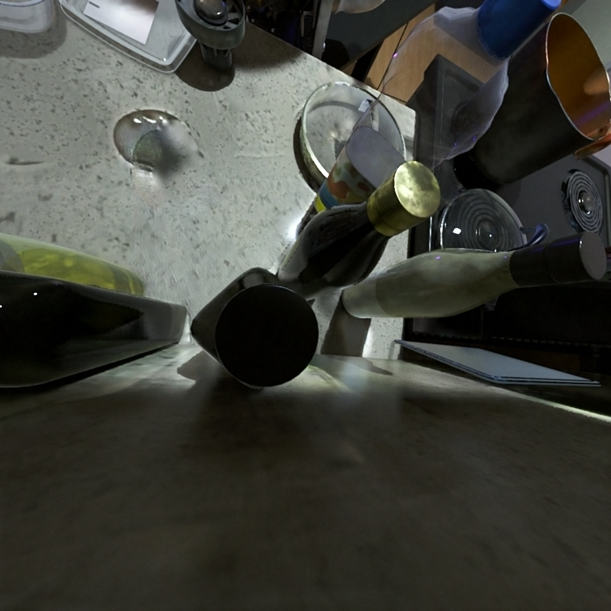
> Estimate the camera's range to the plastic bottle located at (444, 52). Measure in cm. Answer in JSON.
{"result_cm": 14.4}
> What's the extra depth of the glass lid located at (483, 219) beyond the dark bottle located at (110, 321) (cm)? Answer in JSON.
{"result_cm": 23.9}
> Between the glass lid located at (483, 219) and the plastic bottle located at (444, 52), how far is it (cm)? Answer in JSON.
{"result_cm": 33.0}
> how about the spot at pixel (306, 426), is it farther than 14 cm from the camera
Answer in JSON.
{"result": false}
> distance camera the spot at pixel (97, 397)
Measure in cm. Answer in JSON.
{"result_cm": 10.3}
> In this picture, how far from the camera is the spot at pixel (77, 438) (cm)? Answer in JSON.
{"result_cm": 7.2}
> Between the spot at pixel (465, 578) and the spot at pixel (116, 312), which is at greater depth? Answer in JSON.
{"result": "spot at pixel (116, 312)"}
